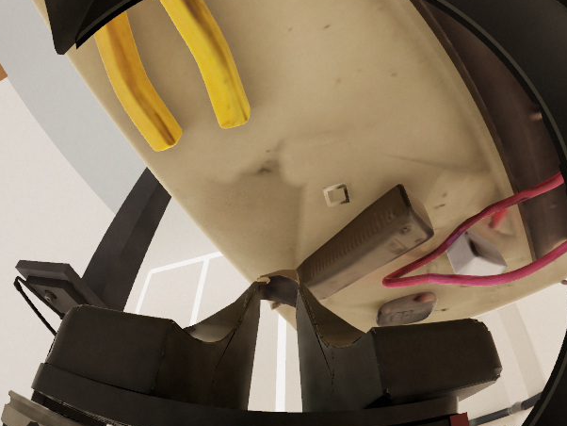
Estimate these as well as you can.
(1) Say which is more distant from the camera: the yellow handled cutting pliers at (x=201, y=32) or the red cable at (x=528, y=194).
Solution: The red cable
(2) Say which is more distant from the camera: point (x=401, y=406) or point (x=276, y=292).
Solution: Point (x=276, y=292)
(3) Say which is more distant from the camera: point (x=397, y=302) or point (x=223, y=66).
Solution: Point (x=397, y=302)
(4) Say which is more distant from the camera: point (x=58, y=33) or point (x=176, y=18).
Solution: Point (x=176, y=18)
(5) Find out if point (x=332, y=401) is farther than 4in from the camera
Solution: No
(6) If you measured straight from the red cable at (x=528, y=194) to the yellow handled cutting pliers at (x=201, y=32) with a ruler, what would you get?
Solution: 7.4in
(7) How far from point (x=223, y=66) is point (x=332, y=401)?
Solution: 4.5in
